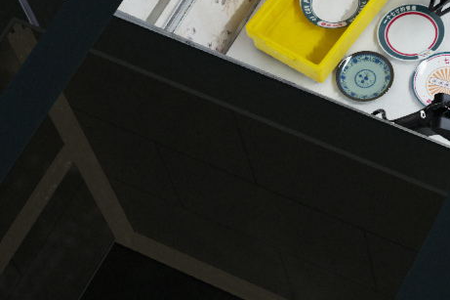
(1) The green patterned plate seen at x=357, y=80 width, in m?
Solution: approximately 0.15 m
